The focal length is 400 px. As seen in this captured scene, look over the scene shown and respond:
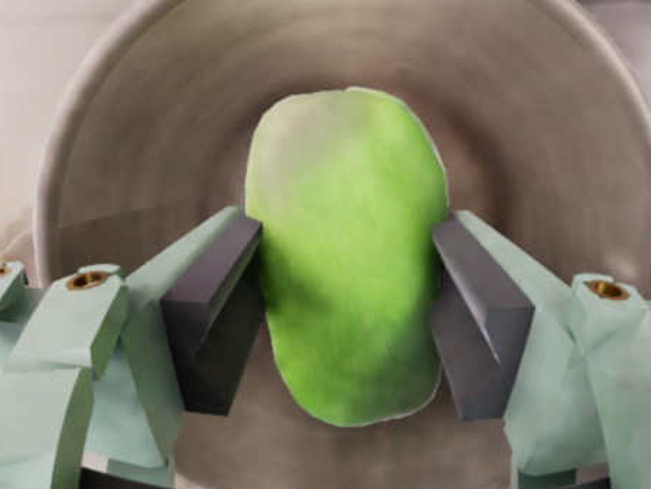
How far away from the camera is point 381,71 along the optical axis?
0.114m

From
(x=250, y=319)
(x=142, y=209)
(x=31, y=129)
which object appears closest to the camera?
(x=250, y=319)

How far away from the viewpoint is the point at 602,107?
66 mm

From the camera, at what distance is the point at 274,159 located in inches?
3.32

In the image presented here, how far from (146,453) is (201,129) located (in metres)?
0.091

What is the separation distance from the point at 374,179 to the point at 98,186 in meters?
0.066

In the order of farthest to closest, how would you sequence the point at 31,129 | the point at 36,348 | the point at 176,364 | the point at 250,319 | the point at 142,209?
1. the point at 31,129
2. the point at 142,209
3. the point at 250,319
4. the point at 176,364
5. the point at 36,348

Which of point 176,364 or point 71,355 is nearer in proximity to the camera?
point 71,355

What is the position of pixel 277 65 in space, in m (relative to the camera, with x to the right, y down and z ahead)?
(-0.013, -0.051, 0.104)

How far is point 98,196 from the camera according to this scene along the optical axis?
87 mm

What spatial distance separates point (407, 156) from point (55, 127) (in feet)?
0.247

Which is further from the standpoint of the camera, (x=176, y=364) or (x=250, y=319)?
(x=250, y=319)

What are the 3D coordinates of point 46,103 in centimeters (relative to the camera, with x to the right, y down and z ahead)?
(-15.4, -7.9, 17.1)

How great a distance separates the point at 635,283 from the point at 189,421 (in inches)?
5.08

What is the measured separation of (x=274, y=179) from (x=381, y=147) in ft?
0.079

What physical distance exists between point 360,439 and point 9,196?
0.232 m

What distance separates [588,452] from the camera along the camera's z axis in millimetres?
44

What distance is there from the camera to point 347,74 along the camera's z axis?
0.117 meters

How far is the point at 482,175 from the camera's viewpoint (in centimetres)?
12.6

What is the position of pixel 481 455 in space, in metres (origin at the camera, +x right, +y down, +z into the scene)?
(0.047, 0.064, 0.102)

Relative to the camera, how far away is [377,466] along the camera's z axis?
0.370 ft

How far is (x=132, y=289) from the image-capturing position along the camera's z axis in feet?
0.173

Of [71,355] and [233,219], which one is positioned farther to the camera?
[233,219]
